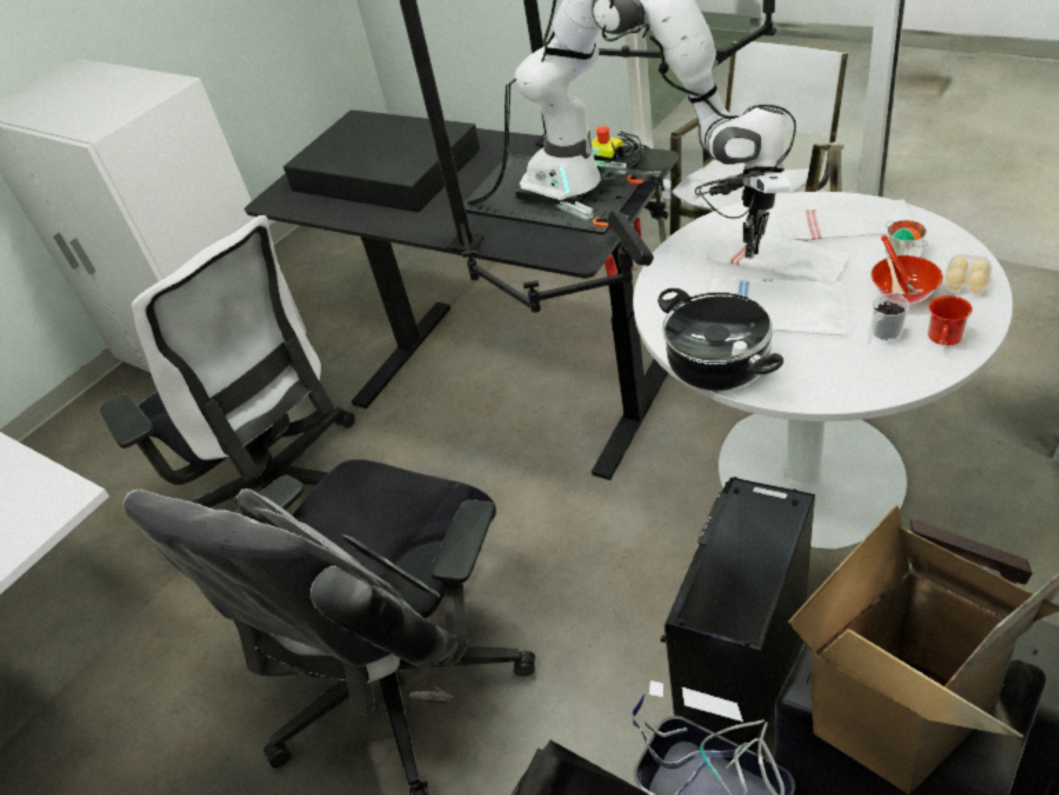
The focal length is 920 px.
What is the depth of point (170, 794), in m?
2.350
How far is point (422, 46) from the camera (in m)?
2.091
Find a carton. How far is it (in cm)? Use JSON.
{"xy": [906, 649], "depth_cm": 163.1}
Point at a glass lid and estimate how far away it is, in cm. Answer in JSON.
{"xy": [741, 334], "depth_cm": 210.5}
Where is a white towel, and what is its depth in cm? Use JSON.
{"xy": [819, 258], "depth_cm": 239.7}
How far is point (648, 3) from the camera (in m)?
1.969
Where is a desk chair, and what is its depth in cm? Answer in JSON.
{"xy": [360, 620], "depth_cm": 169.1}
